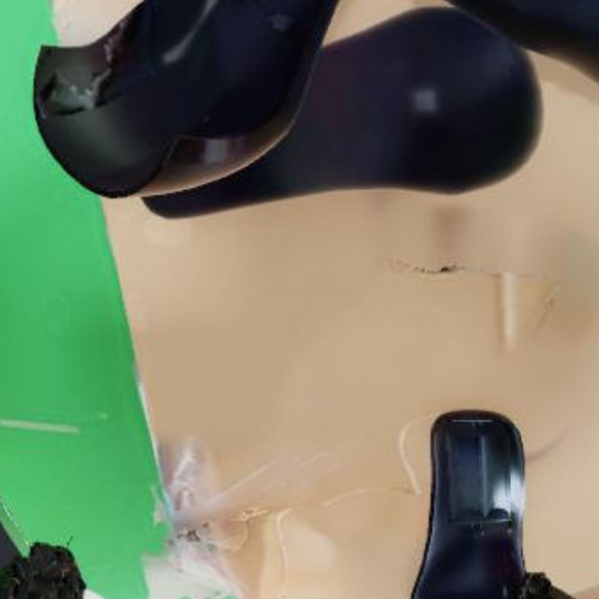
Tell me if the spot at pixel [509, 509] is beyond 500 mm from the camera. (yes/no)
No
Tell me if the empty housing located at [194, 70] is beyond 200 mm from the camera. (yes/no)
No
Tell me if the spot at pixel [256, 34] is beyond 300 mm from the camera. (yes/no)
No
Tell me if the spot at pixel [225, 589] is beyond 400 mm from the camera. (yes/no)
No
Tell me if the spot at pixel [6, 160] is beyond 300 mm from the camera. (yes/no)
No
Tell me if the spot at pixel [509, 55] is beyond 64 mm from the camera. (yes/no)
Yes
